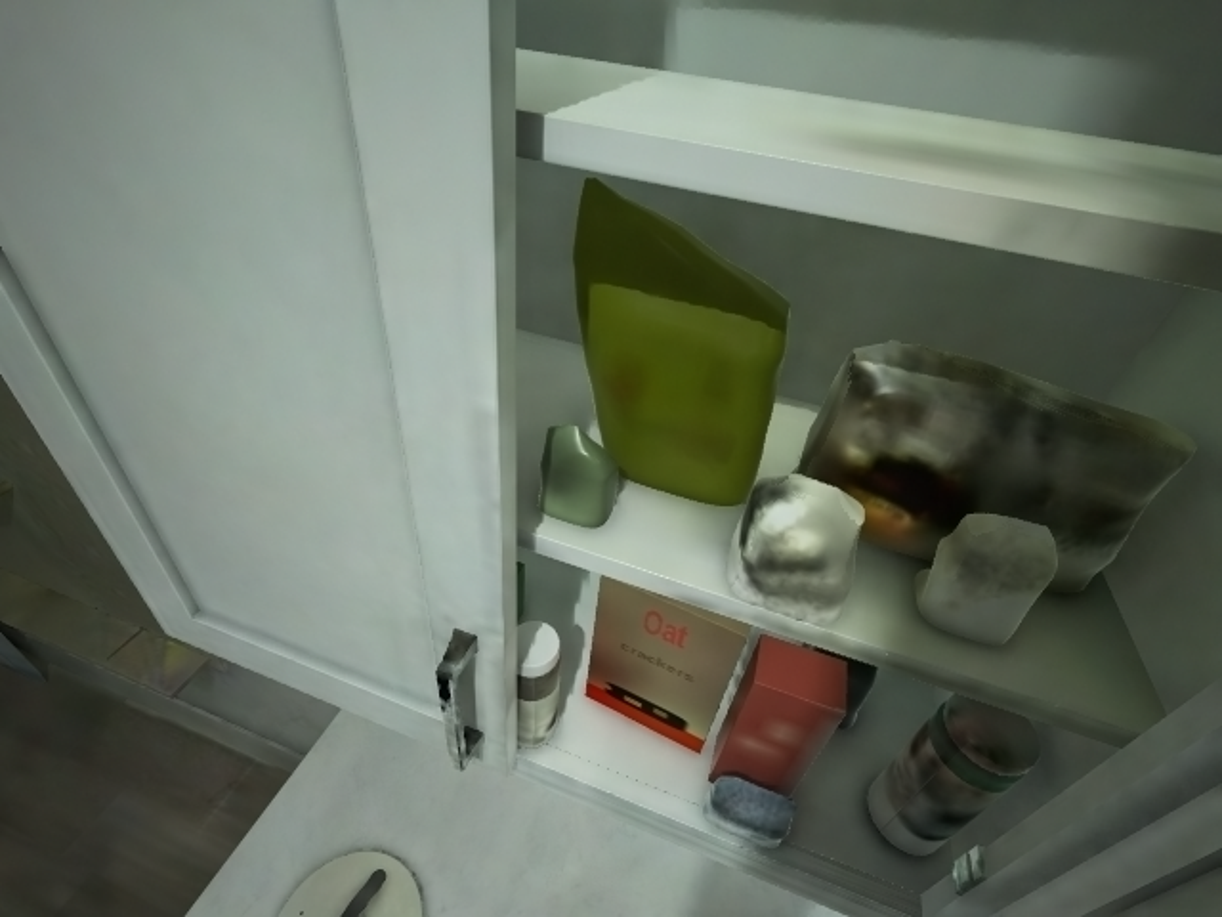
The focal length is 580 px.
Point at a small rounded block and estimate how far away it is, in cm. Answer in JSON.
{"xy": [590, 503], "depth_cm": 38.5}
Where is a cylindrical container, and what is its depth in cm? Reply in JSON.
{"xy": [944, 767], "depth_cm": 42.4}
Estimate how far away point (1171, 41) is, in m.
0.347
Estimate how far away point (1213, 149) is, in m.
0.367
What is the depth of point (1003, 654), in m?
0.348
